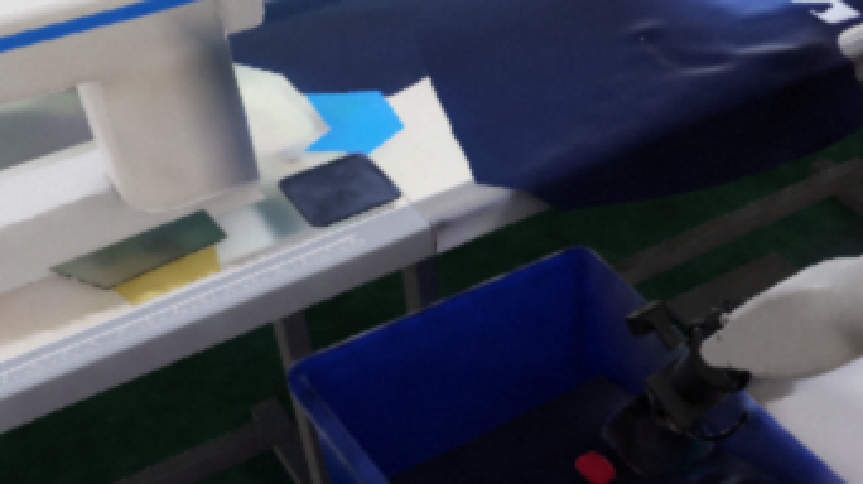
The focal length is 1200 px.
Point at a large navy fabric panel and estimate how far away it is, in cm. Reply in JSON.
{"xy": [768, 81], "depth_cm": 137.0}
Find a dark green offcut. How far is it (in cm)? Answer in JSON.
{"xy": [137, 250], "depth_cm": 115.0}
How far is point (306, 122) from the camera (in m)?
1.312
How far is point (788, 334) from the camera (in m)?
1.119
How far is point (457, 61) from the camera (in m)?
1.401
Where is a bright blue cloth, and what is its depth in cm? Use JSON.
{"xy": [349, 127], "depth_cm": 130.4}
